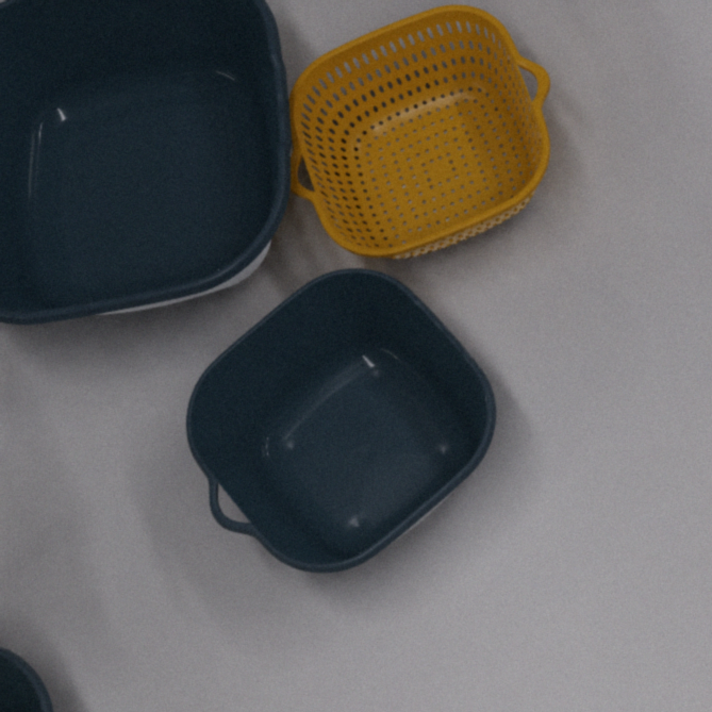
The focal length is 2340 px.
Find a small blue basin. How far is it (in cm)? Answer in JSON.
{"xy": [385, 401], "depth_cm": 133.4}
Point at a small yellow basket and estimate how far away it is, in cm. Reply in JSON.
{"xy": [480, 216], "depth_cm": 129.6}
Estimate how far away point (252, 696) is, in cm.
129.2
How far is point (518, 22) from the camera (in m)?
1.402
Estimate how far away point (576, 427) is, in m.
1.308
